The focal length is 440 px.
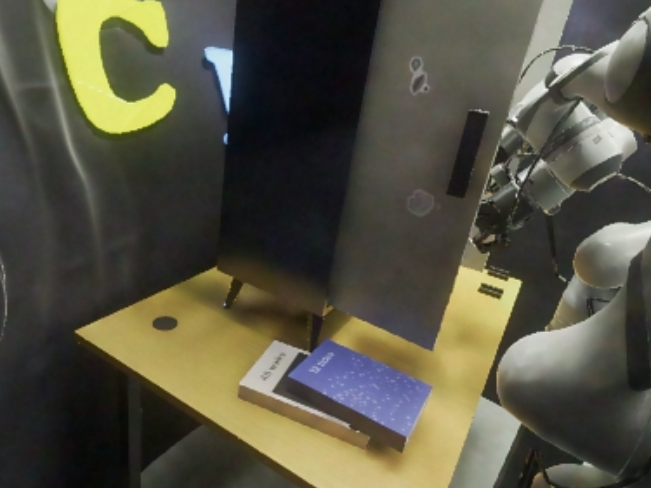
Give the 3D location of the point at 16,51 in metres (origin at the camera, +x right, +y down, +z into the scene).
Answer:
(-0.591, -0.362, 0.799)

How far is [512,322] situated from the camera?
2040mm

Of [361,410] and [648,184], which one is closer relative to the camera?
[361,410]

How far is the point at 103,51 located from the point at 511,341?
6.331 feet

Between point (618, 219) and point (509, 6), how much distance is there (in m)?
1.415

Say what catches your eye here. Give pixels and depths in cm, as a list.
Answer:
- blue book [368, 388]: 86.4 cm
- white book [275, 370]: 91.7 cm

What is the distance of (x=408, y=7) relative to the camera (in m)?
0.771

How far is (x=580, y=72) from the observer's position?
63.4cm

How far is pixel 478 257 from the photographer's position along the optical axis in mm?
1334

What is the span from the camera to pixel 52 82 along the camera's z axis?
0.890 m

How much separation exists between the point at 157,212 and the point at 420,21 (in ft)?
2.860

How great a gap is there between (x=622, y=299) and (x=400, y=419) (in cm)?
48.2

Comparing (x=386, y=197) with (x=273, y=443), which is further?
(x=386, y=197)

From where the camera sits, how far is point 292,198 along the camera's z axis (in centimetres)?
95.2

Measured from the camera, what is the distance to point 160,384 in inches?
34.15

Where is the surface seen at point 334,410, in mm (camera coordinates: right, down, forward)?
(10, 312, 823)

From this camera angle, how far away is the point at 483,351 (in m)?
1.196

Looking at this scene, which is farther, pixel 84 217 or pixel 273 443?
pixel 84 217
